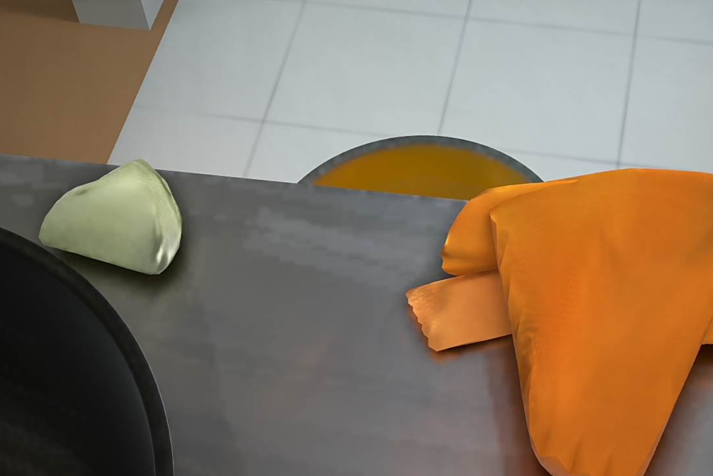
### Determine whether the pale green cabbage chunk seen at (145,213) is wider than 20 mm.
Yes

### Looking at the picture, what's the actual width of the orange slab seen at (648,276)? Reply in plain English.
The orange slab seen at (648,276) is roughly 55 mm across.

